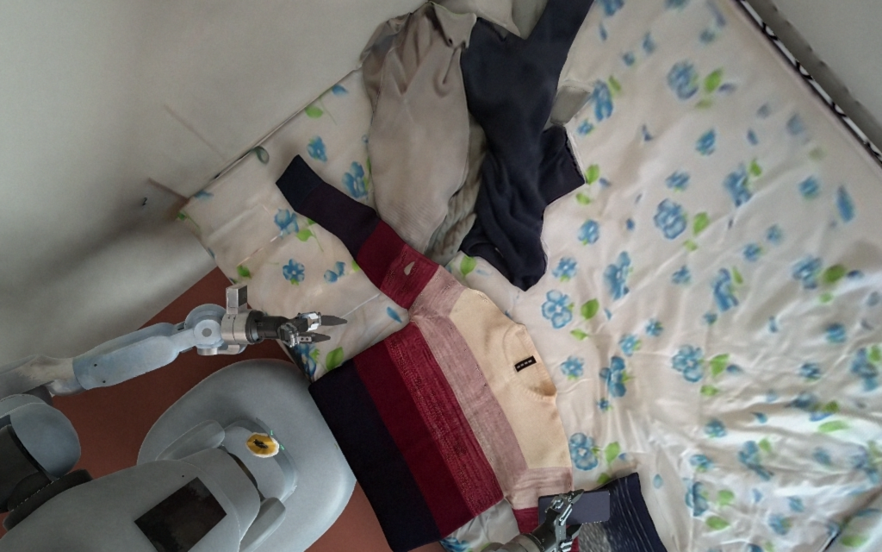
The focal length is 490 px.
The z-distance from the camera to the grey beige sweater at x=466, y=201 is 4 ft.
